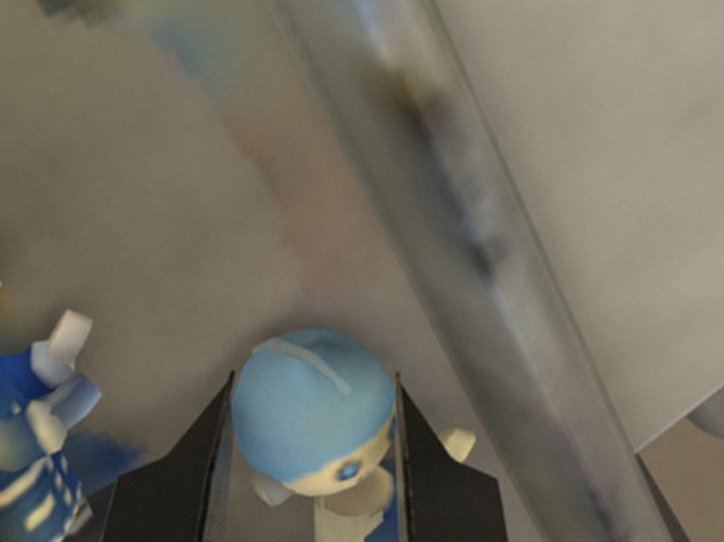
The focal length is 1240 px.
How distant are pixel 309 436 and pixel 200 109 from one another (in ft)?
0.157

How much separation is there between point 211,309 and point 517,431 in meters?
0.054

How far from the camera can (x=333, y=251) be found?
0.188 meters

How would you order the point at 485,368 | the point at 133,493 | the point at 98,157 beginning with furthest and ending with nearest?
the point at 485,368, the point at 98,157, the point at 133,493

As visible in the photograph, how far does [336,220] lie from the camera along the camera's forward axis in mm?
185

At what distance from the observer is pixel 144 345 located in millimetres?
188

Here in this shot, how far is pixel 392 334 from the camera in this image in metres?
0.197

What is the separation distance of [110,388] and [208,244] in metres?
0.028

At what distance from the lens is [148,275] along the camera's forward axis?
0.183 m

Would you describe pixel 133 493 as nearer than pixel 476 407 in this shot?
Yes

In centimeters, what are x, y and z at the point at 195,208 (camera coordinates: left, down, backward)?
(2.4, -0.9, -18.0)

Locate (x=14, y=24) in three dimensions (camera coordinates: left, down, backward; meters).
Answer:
(0.046, -0.032, -0.162)

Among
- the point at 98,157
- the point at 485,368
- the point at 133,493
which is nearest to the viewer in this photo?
the point at 133,493

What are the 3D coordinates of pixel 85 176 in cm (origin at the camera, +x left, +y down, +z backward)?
(3.9, -1.3, -17.4)

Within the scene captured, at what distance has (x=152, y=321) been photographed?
0.186 metres

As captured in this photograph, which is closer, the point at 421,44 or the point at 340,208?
the point at 421,44

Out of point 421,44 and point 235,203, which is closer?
point 421,44

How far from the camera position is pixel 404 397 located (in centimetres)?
17.7

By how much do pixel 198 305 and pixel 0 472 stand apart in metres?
0.040

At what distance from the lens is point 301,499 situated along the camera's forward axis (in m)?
0.208

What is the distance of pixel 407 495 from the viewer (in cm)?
15.2

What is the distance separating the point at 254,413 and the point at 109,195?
0.122 ft
